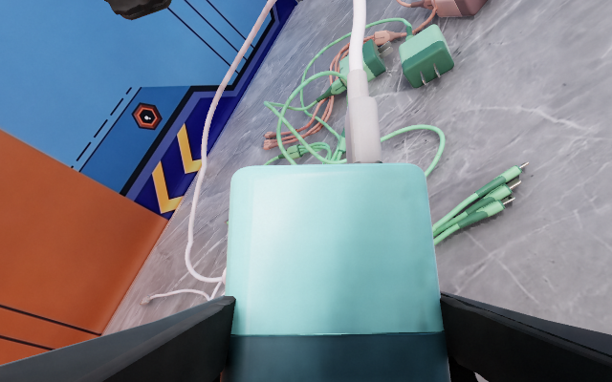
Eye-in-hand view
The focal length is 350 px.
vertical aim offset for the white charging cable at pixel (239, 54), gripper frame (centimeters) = 8 up
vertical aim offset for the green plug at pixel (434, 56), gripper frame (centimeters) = 9 up
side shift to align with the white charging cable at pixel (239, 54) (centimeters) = 5 left
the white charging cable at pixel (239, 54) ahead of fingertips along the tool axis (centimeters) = 16
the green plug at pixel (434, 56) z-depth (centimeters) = 30
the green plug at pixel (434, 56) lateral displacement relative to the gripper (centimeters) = 11 right
